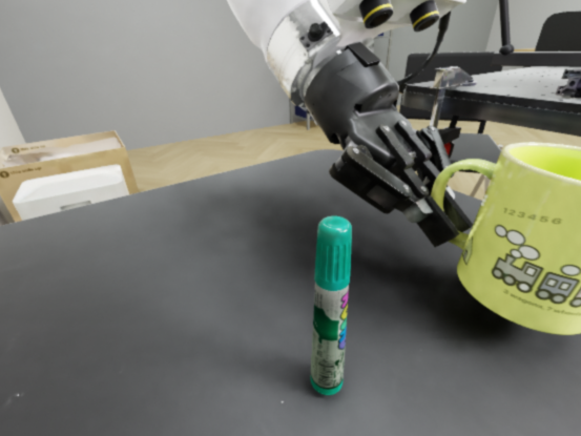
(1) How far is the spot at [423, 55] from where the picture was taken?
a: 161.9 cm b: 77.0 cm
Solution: a
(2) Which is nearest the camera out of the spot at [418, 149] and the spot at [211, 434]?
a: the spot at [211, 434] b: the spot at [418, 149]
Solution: a
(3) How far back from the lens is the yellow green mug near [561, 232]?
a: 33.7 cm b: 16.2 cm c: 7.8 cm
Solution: b
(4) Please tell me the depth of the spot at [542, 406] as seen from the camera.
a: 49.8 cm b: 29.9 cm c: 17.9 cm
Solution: c
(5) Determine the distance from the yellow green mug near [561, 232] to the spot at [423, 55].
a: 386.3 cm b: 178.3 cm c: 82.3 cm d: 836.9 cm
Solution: b
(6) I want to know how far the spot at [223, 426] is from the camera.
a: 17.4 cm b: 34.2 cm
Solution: a
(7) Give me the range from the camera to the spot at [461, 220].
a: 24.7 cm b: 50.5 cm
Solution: a
